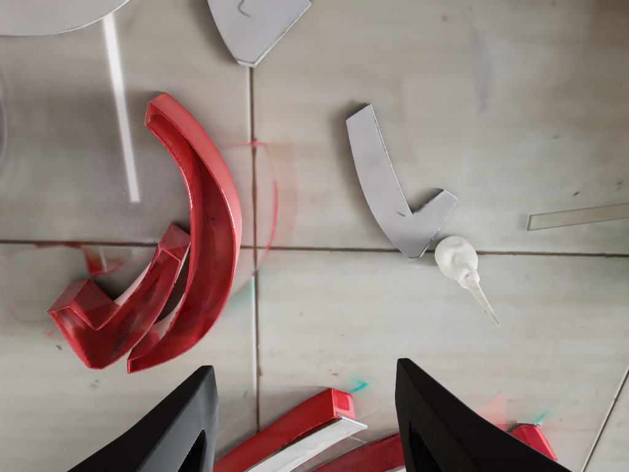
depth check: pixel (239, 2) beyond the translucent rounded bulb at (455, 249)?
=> no
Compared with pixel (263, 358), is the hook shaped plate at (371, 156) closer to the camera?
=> yes
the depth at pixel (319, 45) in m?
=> 0.335 metres
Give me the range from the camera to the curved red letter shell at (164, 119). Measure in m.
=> 0.343 metres
